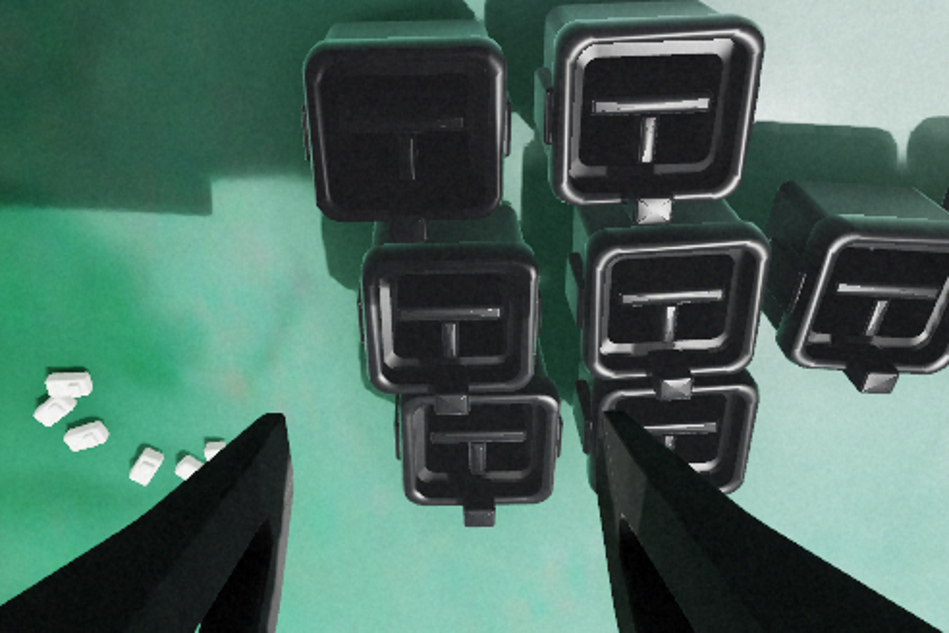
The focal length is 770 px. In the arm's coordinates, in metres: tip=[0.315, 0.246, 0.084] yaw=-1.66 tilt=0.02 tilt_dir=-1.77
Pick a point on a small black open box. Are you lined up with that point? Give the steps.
Small black open box: at (433, 157)
Spot straight below the gripper: (437, 297)
Offset right in the picture ≈ 0.000 m
Offset up in the picture ≈ 0.030 m
Picture right, in the arm's axes = (cos(yaw), sin(yaw)) = (cos(-1.66), sin(-1.66)) = (-0.089, -0.996)
Picture up, in the arm's axes = (-sin(yaw), cos(yaw)) = (0.996, -0.089)
Move = offset right × picture right + offset up × picture up = 0.000 × (-0.089, -0.996) + 0.030 × (0.996, -0.089) = (0.030, -0.003) m
New position = tip + move = (0.315, 0.246) + (0.030, -0.003) = (0.345, 0.243) m
Length of the move = √(0.030² + (-0.003)²) = 0.030 m
Lined up (within 0.02 m)? 0.030 ≥ 0.02, so no
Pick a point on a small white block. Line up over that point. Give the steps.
Small white block: at (54, 383)
Spot straight below the gripper: (437, 297)
Offset right in the picture ≈ -0.082 m
Offset up in the picture ≈ -0.021 m
Picture right, in the arm's axes = (cos(yaw), sin(yaw)) = (cos(-1.66), sin(-1.66)) = (-0.089, -0.996)
Picture up, in the arm's axes = (-sin(yaw), cos(yaw)) = (0.996, -0.089)
Move = offset right × picture right + offset up × picture up = -0.082 × (-0.089, -0.996) + (-0.021) × (0.996, -0.089) = (-0.014, 0.084) m
New position = tip + move = (0.315, 0.246) + (-0.014, 0.084) = (0.301, 0.330) m
Length of the move = √((-0.014)² + 0.084²) = 0.085 m
Lined up before the move (within 0.02 m)? 0.085 ≥ 0.02, so no
